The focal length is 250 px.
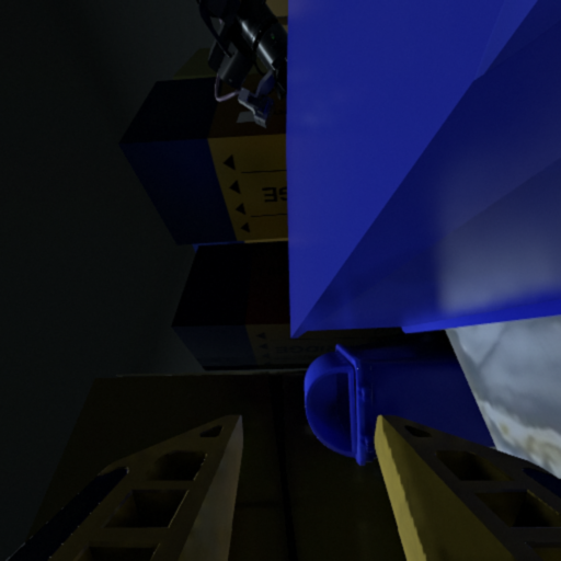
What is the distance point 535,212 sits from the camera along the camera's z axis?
0.162ft

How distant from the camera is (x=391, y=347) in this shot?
4.093 feet

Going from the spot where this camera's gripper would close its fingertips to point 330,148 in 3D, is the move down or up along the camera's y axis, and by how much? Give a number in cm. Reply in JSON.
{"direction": "up", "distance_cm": 7.6}

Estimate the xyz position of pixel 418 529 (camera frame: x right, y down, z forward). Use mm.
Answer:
(34, 61, 62)

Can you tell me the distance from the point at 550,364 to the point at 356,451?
3.463ft

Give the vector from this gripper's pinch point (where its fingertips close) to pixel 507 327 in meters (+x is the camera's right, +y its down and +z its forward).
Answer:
(0.219, -0.003, 0.169)

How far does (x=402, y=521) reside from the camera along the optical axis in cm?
6.9

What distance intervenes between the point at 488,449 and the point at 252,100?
0.53 meters

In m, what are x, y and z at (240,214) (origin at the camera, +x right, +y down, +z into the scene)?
(-0.223, -0.370, 1.418)

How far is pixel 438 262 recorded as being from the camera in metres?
0.08

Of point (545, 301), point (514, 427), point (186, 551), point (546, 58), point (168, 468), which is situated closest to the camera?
point (546, 58)

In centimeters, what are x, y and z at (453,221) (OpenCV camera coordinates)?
(1.8, -0.6, 2.7)

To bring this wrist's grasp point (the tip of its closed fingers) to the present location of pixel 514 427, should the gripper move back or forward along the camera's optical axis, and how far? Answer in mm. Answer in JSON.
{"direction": "forward", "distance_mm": 165}

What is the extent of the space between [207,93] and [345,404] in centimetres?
179.9

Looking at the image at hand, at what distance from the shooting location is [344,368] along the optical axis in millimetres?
1076

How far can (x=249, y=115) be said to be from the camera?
3.478 feet

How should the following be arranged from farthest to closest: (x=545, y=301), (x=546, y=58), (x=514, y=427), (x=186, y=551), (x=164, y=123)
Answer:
(x=164, y=123), (x=514, y=427), (x=545, y=301), (x=186, y=551), (x=546, y=58)

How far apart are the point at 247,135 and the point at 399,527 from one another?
1.23m

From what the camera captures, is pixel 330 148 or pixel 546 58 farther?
pixel 330 148

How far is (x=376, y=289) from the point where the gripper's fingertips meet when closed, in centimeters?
6.4

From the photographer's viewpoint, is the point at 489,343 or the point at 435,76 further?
the point at 489,343

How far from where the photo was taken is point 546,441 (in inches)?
8.68

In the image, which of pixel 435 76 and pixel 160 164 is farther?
pixel 160 164

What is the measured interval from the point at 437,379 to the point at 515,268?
117.7 centimetres

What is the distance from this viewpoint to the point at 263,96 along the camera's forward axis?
0.45 m

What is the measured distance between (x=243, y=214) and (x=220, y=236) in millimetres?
227

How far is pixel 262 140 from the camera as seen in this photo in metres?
1.09
